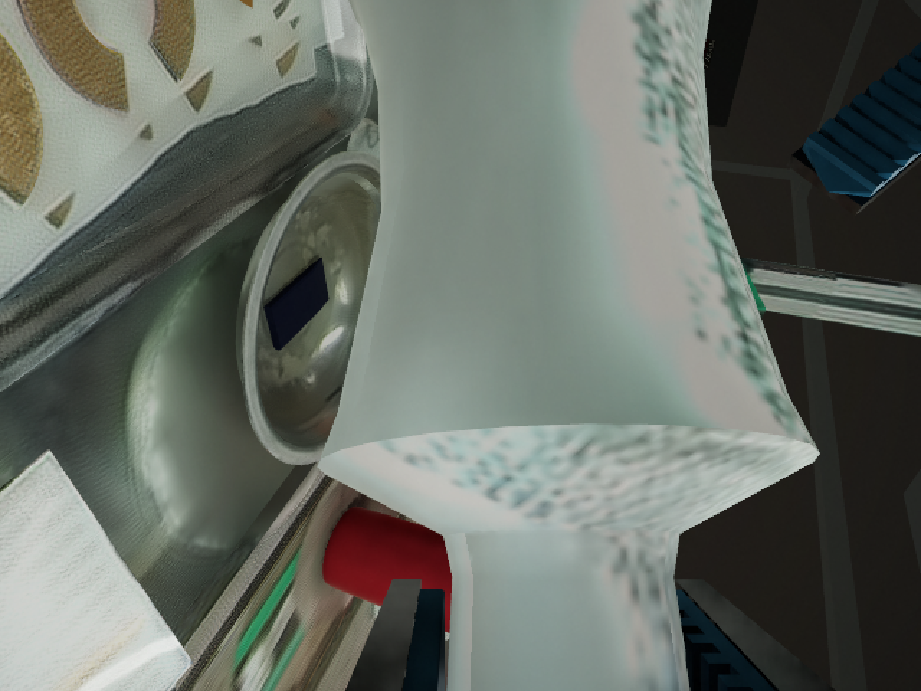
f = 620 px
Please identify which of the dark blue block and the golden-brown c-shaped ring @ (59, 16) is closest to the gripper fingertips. The golden-brown c-shaped ring
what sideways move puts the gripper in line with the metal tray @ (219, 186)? Left 0.135 m
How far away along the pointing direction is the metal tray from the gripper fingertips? 0.239 m
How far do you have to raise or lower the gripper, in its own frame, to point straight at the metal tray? Up 0.122 m
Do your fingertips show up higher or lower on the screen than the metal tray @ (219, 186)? Lower
